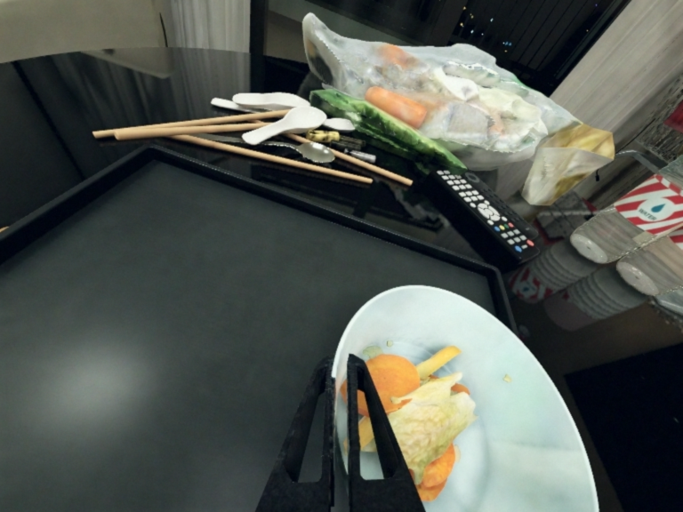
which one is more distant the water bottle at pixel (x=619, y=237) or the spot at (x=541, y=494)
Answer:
water bottle at pixel (x=619, y=237)
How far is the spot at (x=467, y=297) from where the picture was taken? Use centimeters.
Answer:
23.3
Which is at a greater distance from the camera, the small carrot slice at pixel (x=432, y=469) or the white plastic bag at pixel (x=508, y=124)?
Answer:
white plastic bag
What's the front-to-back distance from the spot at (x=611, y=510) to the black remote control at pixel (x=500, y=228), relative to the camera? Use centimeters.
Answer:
14.2
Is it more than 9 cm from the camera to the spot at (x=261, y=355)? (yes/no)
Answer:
yes
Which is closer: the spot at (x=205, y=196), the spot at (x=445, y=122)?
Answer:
spot at (x=205, y=196)
